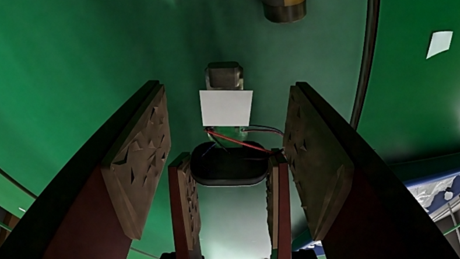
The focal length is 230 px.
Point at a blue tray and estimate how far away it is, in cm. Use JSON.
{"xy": [407, 173], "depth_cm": 16.0}
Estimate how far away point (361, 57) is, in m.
0.104
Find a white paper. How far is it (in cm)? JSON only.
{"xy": [218, 111], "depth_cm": 8.0}
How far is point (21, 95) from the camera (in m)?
0.114
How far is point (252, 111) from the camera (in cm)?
12.9
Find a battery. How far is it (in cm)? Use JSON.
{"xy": [281, 3], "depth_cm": 7.1}
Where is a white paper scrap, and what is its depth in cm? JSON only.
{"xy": [442, 42], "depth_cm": 9.0}
